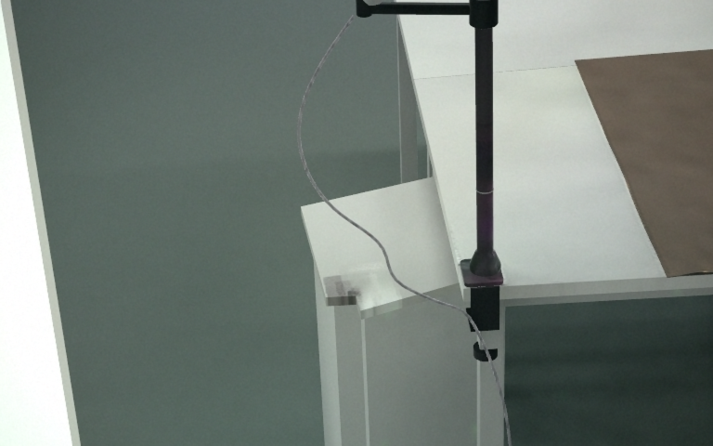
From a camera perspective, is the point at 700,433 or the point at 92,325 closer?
the point at 700,433

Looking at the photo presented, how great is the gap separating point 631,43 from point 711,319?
0.780m

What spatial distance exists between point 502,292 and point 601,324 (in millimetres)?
1242

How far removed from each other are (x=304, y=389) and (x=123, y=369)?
1.358 feet

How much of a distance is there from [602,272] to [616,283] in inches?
1.18

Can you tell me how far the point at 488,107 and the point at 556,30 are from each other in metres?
0.984

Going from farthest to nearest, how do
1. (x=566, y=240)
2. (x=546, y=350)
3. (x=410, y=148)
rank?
(x=410, y=148)
(x=546, y=350)
(x=566, y=240)

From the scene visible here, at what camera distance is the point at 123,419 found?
3564mm

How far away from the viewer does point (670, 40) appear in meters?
3.337

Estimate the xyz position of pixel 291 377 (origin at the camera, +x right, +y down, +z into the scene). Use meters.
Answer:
(-0.141, 0.339, 3.668)

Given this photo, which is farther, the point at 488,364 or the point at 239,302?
the point at 239,302

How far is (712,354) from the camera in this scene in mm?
3682

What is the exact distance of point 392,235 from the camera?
2926 mm

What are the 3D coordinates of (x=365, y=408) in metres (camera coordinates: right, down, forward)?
(0.015, 0.321, 2.905)

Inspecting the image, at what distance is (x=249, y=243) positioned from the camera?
4143 millimetres

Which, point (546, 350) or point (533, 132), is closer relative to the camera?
point (533, 132)

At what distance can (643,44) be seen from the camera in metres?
3.330

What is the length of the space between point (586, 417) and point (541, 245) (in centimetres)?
91.4

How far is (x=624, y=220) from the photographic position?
275.3 centimetres

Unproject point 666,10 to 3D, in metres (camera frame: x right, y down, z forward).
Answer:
(0.639, -0.438, 3.456)

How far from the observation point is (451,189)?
2.871 meters

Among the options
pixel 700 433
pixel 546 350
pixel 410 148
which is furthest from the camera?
pixel 410 148

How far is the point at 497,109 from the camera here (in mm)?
3125
